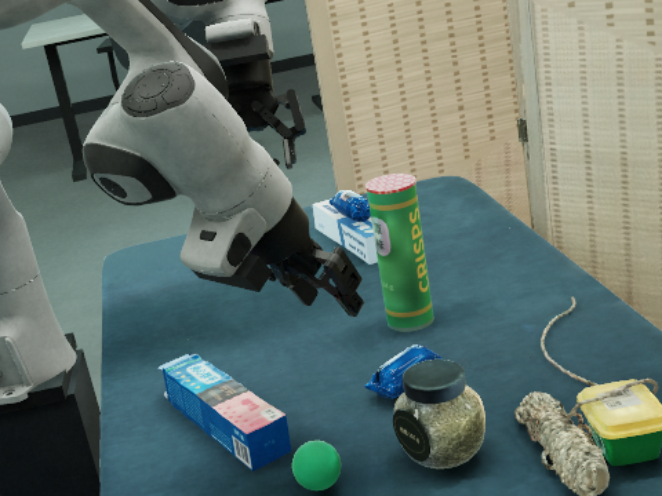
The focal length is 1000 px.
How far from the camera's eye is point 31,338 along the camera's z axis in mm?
1332

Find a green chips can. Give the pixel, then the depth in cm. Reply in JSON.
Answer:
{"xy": [406, 290], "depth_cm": 133.6}

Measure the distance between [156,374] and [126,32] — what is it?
0.555 m

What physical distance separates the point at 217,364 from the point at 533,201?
721mm

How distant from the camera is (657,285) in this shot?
170.7 cm

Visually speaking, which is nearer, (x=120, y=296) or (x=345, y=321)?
(x=345, y=321)

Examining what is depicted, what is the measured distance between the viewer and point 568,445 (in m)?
0.995

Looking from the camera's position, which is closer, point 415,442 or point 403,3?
point 415,442

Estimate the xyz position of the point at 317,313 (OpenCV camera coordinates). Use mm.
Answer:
(-19, 96, 1460)

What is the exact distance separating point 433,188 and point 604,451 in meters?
0.937

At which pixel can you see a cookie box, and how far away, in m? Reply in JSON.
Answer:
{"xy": [219, 408], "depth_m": 1.148}

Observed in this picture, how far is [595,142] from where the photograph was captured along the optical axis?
1.677m

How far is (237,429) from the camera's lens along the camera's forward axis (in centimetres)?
110.3

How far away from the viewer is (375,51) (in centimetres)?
207.6

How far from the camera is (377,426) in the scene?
3.780 feet

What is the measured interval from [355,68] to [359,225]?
21.57 inches

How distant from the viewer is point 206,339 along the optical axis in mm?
1438

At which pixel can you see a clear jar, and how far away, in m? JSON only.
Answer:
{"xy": [465, 418], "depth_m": 1.023}

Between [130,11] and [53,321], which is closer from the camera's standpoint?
[130,11]

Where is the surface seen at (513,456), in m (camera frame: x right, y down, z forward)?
(0.193, 0.220, 1.057)
